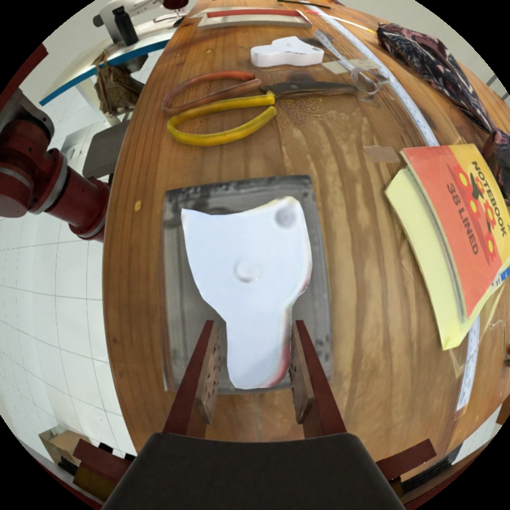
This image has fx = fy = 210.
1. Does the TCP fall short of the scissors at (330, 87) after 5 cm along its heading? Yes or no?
Yes.
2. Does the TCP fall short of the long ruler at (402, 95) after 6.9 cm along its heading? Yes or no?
Yes.
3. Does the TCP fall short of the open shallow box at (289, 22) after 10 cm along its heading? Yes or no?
Yes.
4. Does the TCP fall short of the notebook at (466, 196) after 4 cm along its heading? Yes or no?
Yes.
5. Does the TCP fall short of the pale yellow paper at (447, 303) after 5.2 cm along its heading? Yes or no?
No.
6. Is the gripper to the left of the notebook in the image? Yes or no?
Yes.
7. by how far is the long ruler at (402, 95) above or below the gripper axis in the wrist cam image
Up: 20.5 cm.
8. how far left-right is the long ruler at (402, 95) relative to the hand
Right: 18.8 cm.
